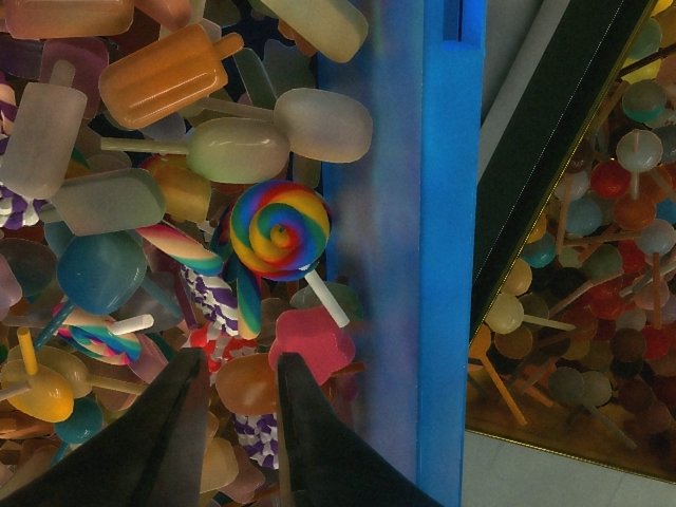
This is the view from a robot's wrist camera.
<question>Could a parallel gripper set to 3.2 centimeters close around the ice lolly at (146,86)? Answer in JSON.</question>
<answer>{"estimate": true}</answer>
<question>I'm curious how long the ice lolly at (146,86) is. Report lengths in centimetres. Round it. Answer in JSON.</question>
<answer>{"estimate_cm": 3}</answer>
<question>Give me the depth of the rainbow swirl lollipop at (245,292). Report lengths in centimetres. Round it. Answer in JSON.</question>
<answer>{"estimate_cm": 18}</answer>
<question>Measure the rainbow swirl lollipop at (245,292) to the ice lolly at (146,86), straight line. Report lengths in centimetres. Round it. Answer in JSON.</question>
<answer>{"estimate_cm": 6}</answer>
